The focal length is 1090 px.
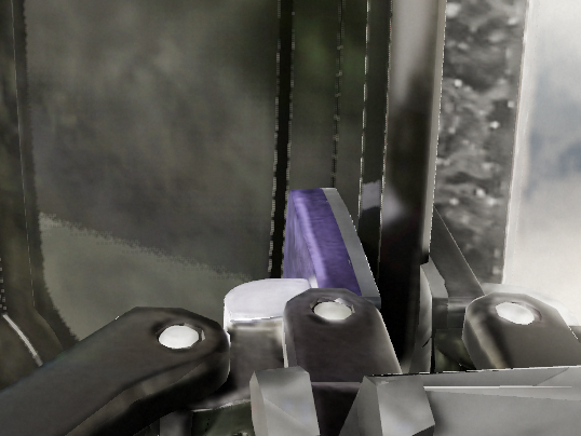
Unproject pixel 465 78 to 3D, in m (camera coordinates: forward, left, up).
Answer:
(0.200, -0.032, 0.026)

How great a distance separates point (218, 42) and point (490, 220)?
0.06 meters

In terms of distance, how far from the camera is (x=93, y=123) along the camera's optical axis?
225 millimetres

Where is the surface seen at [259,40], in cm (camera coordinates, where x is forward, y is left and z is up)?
(19.9, 0.6, 3.3)

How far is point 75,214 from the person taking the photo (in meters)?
0.24

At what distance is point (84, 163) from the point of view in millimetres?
230

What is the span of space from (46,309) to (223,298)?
0.164 ft

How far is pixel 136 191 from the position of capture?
0.23 m

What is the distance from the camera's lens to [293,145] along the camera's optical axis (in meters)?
0.21

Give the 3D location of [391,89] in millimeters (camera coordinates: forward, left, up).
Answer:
(137, -13, 16)

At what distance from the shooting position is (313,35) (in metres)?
0.20

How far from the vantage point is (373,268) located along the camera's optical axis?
0.499 feet

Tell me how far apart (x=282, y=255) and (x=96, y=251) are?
0.05m

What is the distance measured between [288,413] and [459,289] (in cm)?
6.0

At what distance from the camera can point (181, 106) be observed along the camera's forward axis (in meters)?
0.21

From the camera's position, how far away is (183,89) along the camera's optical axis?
8.31 inches
